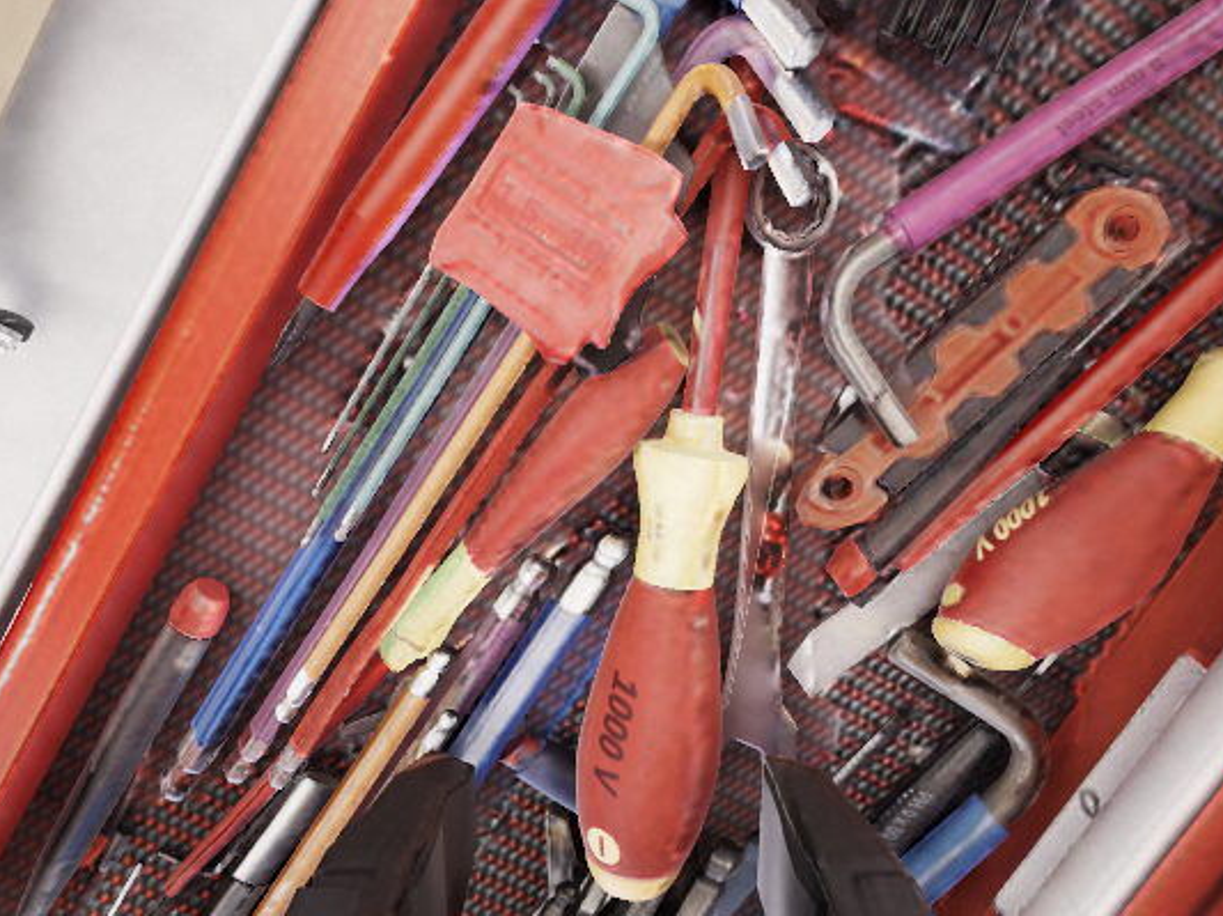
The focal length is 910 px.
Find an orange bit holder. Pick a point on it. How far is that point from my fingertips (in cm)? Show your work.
Where the fingertips would meet: at (616, 818), depth ≈ 16.0 cm
Orange bit holder: at (1093, 262), depth ≈ 20.6 cm
Forward = object depth - fingertip depth = 20.6 - 16.0 = 4.6 cm
Right of the fingertips ≈ 10.8 cm
Down from the fingertips ≈ -10.8 cm
Total distance = sqrt(forward^2 + right^2 + down^2) = sqrt(4.6^2 + 10.8^2 + (-10.8)^2) = 16.0 cm
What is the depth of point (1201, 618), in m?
0.220
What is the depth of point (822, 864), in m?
0.128
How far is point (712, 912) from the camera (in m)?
0.233
